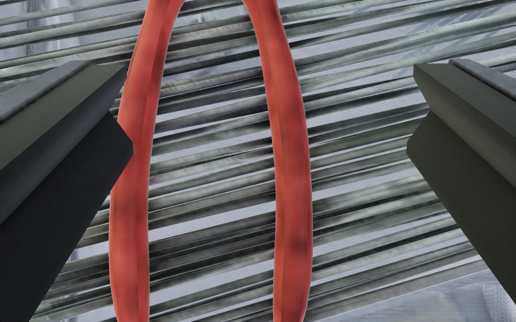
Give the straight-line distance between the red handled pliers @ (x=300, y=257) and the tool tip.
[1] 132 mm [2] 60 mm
[2] 60 mm

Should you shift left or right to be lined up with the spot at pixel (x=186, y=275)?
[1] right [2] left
[2] left

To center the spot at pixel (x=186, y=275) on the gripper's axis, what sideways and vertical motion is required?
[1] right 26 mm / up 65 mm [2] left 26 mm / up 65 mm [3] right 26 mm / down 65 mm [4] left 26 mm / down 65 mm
[4] left 26 mm / down 65 mm

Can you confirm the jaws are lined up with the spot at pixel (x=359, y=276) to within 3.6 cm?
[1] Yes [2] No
[2] No

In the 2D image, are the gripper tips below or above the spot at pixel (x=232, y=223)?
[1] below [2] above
[2] above

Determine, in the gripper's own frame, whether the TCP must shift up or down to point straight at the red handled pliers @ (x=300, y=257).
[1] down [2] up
[1] down

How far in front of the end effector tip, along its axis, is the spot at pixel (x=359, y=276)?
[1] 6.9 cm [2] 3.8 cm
[2] 3.8 cm

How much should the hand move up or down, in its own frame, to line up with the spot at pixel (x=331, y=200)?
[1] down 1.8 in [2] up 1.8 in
[1] down 1.8 in

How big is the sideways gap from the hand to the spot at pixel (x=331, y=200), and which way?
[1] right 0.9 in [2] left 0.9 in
[1] right 0.9 in

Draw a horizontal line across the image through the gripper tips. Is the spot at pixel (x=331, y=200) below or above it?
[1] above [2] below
[2] below

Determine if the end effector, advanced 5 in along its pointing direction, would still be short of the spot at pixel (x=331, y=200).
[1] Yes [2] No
[2] No

